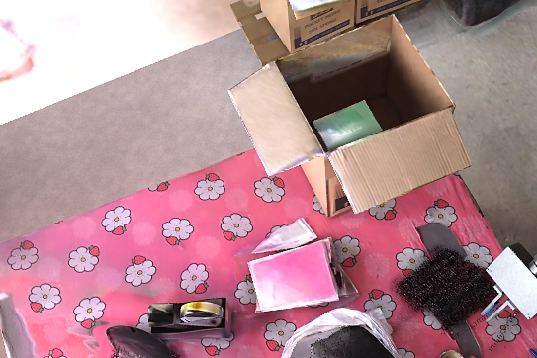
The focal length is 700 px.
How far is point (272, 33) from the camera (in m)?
3.009
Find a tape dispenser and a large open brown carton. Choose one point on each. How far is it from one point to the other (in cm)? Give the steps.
Tape dispenser: pixel (186, 315), depth ≈ 161.6 cm
Large open brown carton: pixel (431, 129), depth ≈ 151.0 cm
Offset across the image ≈ 68.1 cm
Depth offset = 161.6 − 151.0 = 10.6 cm
Total distance = √(offset across the image² + depth offset²) = √(68.1² + 10.6²) = 68.9 cm
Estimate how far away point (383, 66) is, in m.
1.790
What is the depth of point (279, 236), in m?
1.767
